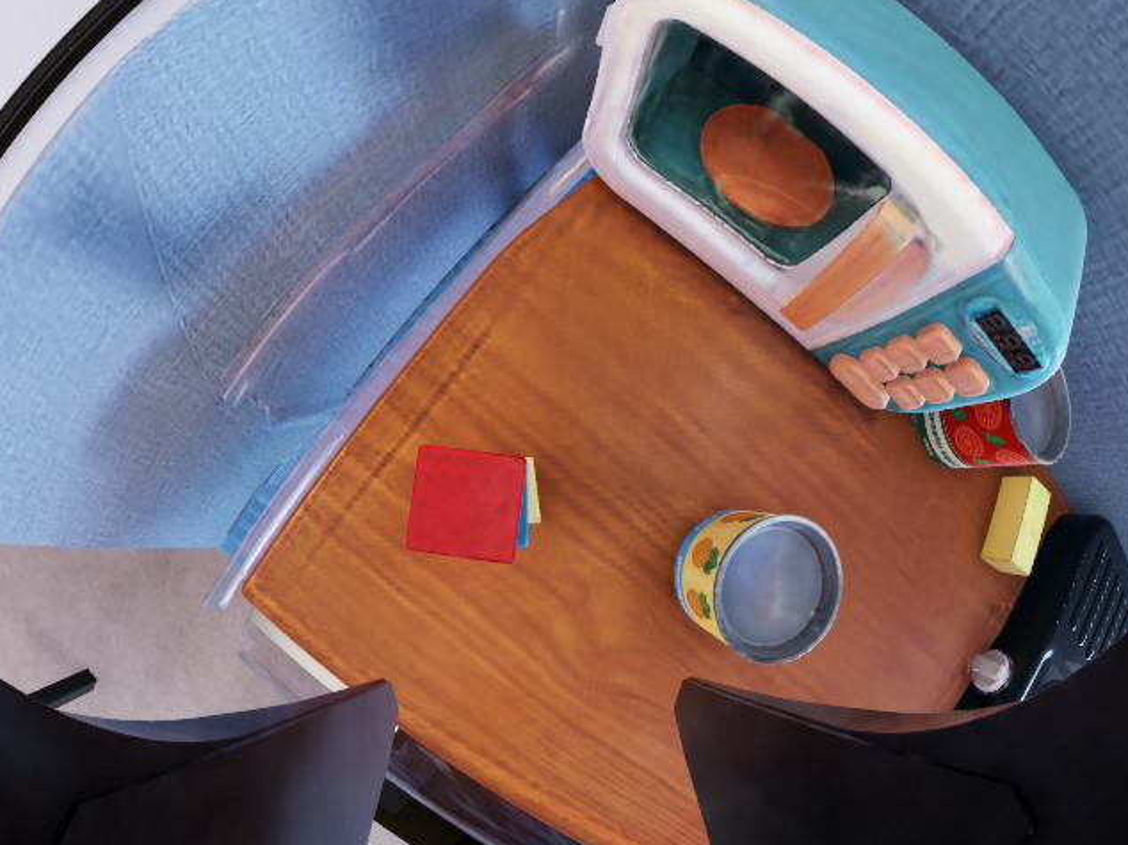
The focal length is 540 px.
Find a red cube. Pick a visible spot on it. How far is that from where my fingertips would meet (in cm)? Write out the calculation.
Where the fingertips would meet: pixel (537, 697), depth ~ 11.3 cm
Red cube: pixel (483, 515), depth ~ 14.4 cm
Ahead = object depth - fingertip depth = 14.4 - 11.3 = 3.1 cm
Right of the fingertips ~ -1.4 cm
Down from the fingertips ~ -3.9 cm
Straight-line distance = sqrt(ahead**2 + right**2 + down**2) = sqrt(3.1**2 + (-1.4)**2 + (-3.9)**2) = 5.2 cm
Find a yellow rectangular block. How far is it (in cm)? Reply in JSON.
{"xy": [1007, 555], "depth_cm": 24.7}
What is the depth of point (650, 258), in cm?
26.6
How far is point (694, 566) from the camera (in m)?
0.235
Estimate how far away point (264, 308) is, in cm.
34.0
